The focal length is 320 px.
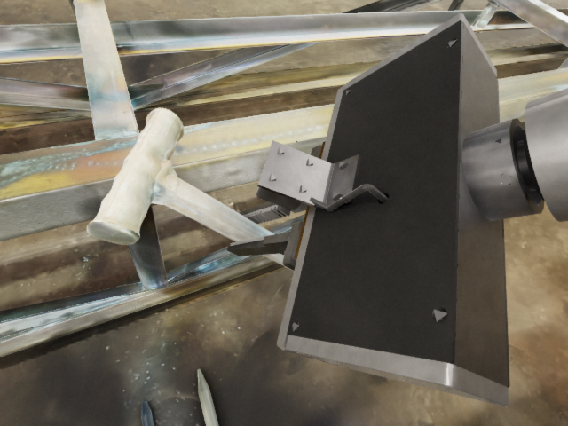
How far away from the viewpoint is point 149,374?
53.5 cm

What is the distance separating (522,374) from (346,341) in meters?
0.72

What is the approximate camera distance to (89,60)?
1.225 ft

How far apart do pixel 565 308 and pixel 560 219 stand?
842 millimetres

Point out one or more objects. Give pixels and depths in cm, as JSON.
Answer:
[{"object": "grey steel punch", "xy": [208, 400], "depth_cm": 50.9}]

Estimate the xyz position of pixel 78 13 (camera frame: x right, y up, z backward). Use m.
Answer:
(-0.277, 0.269, -0.434)

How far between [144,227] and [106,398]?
0.34 meters

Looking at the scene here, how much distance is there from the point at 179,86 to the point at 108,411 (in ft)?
2.32

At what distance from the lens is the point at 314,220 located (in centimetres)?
16.4

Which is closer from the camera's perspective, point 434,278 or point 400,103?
point 434,278

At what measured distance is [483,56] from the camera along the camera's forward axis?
160 mm

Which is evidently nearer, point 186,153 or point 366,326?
point 366,326

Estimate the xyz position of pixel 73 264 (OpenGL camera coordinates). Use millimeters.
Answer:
(-408, -101, -623)

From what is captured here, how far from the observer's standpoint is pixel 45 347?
53.6 centimetres

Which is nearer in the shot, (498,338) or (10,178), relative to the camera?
(498,338)

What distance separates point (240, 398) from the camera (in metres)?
0.53

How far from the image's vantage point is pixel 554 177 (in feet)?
0.32

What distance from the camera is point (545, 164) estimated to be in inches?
3.82
